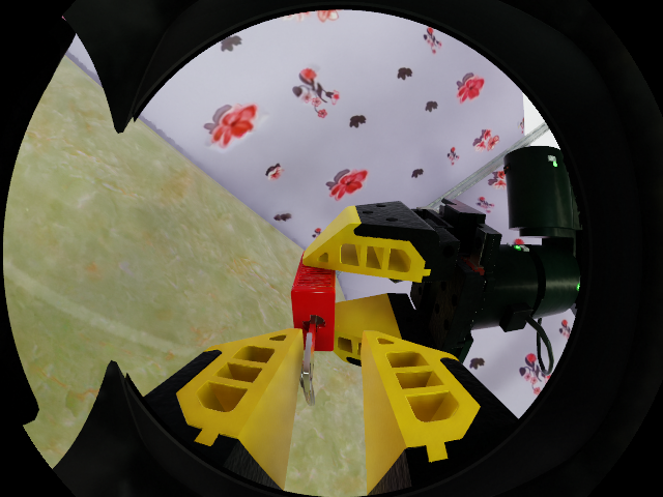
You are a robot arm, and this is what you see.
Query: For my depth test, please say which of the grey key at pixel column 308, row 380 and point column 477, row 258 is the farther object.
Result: Point column 477, row 258
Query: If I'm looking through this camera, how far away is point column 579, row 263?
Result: 0.121 meters
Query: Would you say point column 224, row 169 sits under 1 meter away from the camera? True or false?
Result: True
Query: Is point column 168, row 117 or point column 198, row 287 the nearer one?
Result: Point column 198, row 287
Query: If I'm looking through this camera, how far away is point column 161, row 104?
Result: 0.346 meters
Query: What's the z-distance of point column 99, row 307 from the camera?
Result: 0.151 meters
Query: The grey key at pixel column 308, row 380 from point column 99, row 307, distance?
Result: 0.217 meters
